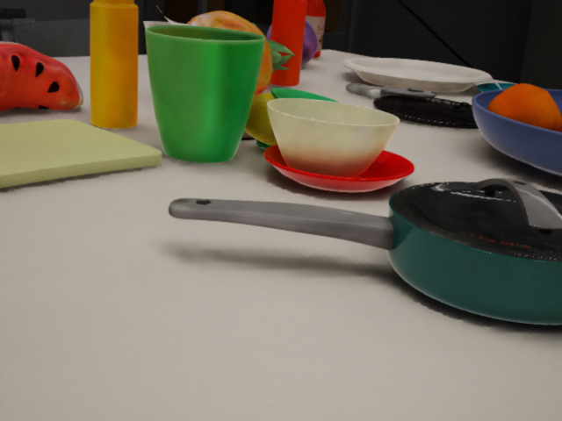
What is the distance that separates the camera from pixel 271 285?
1.109 feet

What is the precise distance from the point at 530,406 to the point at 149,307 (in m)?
0.142

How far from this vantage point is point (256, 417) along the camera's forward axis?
0.790 feet

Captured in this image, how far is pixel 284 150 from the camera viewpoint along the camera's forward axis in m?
0.484

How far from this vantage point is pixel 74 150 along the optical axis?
0.490 meters

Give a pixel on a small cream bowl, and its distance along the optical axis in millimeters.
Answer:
(330, 151), 465 millimeters

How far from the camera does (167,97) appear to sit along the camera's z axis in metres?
0.504

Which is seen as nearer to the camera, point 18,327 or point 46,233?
point 18,327

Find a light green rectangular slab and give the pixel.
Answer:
(31,151)

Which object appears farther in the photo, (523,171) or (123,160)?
(523,171)

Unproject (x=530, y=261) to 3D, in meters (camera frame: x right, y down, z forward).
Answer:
(0.094, 0.019, 0.303)

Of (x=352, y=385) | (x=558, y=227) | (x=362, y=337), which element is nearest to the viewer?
(x=352, y=385)

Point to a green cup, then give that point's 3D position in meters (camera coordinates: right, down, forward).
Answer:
[223,75], at (-0.035, -0.083, 0.494)

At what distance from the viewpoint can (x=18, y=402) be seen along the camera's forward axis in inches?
9.39

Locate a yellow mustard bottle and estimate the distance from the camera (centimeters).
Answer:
(108,53), 57.7 centimeters

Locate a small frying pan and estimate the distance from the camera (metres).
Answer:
(449,271), 0.318 metres

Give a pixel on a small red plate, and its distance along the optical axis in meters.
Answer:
[377,176], 0.512 meters

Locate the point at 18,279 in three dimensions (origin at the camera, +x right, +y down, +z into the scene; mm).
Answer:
(-106, 28, 323)

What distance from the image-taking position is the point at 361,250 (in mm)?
388

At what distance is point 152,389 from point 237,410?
0.028m

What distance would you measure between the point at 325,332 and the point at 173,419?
8.1 cm

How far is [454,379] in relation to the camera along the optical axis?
0.273 m

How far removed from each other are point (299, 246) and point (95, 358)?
0.143 m
